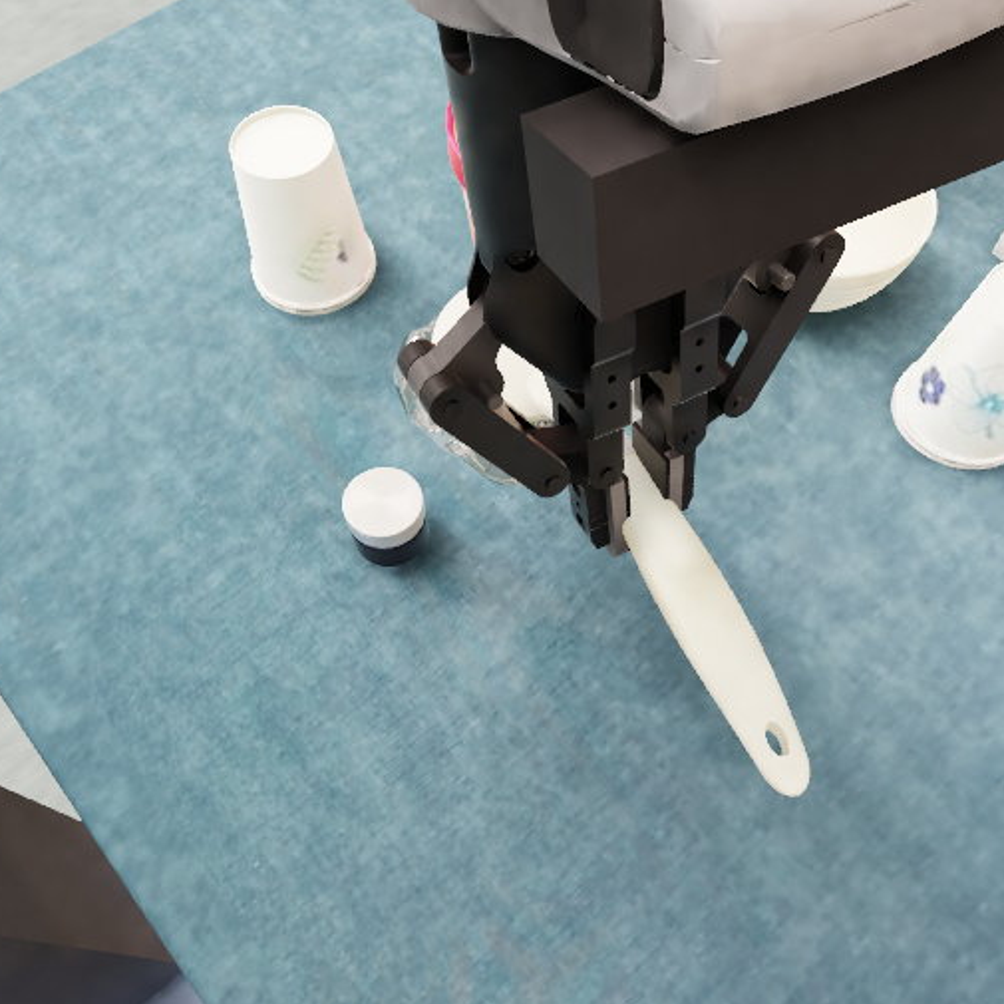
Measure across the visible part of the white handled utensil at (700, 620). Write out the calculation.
True size ≈ 2.4 cm
Endpoints: (674, 635), (737, 600)
Size in the image = √((737 − 674)² + (635 − 600)²) = 72 px
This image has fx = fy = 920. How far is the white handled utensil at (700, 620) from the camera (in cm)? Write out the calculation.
Distance = focal length × true size ÷ size in the image = 920 × 2.4 ÷ 72 = 30.7 cm
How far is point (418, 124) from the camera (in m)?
0.61
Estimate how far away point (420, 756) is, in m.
0.44
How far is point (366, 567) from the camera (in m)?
0.48
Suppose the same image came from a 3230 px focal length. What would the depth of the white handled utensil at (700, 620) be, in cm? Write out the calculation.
Distance = focal length × true size ÷ size in the image = 3230 × 2.4 ÷ 72 = 107.7 cm
